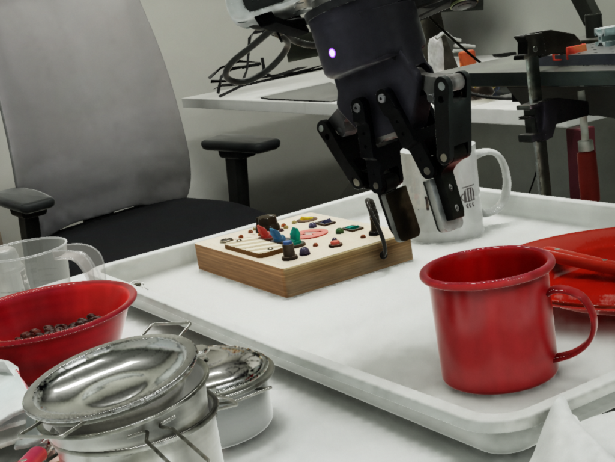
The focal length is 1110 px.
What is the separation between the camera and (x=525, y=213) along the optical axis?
1.208m

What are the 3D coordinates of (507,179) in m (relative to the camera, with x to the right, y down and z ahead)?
(0.215, -0.055, 1.189)

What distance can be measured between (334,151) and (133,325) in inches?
13.02

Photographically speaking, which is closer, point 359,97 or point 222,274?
point 359,97

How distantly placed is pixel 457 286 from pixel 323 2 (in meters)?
0.213

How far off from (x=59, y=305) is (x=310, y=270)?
0.233 m

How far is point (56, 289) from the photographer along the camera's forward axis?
100.1 centimetres

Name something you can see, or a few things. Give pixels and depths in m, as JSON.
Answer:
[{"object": "round metal container", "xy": [112, 438], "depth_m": 0.577}, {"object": "wooden button board", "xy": [246, 255], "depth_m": 1.098}, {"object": "red mug", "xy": [500, 347], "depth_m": 0.723}]

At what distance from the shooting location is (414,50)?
75.0 cm

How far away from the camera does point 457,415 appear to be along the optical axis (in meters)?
0.653

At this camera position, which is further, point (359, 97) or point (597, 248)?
point (597, 248)

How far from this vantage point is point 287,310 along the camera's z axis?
99.9cm

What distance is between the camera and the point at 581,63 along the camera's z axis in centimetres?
128.6

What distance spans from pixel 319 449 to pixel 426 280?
0.433 ft

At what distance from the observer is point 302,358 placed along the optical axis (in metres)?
0.798

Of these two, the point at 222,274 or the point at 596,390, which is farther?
the point at 222,274

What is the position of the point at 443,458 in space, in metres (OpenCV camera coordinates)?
(0.082, 0.137, 0.669)

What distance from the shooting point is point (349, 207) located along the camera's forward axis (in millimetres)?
1323
